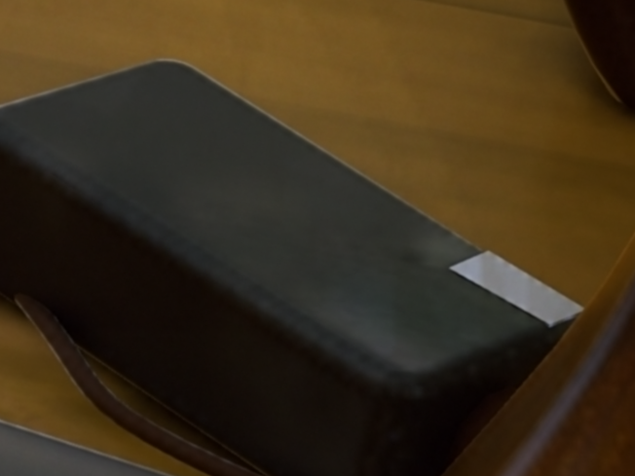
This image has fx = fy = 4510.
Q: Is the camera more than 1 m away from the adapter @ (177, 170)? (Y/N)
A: N
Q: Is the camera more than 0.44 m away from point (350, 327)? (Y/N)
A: Y
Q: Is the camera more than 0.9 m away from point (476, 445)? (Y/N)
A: N
